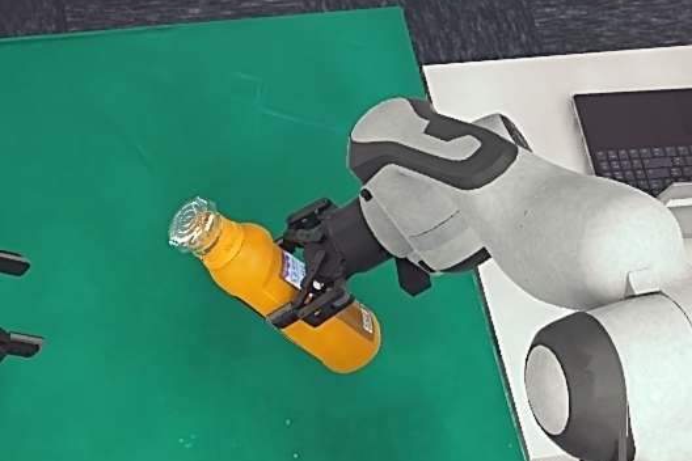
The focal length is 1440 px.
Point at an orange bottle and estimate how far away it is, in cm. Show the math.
Position in the image: (248, 254)
Opposite edges: (228, 293), (271, 235)
Apparent size = √((271 − 228)² + (293 − 235)²) = 72 px
True size ≈ 7.7 cm
Depth = focal length × true size ÷ apparent size = 1440 × 7.7 ÷ 72 = 154.0 cm
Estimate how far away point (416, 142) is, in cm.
128.8
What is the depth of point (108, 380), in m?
1.761
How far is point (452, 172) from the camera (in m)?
1.219
